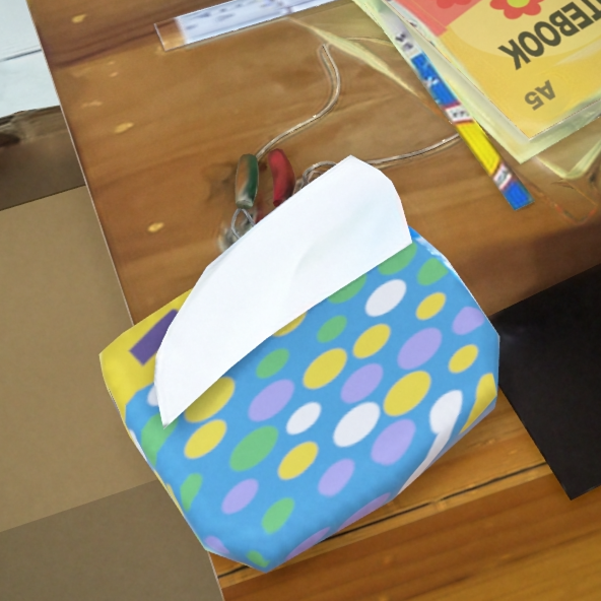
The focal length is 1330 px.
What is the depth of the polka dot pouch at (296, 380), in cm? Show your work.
Physical size ≈ 19.3 cm
Endpoints: (159, 479), (453, 268)
Size in pixels = √((453 − 159)² + (479 − 268)²) = 362 px
Distance from the camera = focal length × physical size / size in pixels = 1330 × 19.3 / 362 = 70.9 cm
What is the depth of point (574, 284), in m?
0.74
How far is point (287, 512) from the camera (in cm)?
64.6
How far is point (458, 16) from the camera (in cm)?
84.6
